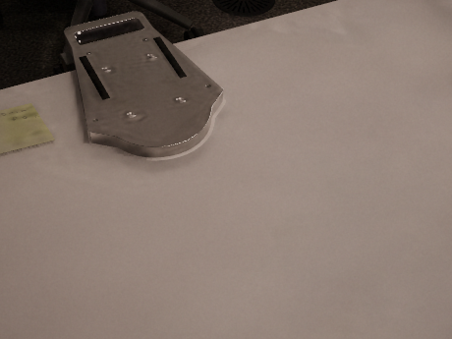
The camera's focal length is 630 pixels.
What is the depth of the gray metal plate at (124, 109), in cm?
88.2
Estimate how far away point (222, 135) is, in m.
0.829
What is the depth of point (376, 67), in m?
0.936
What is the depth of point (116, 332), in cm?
63.9
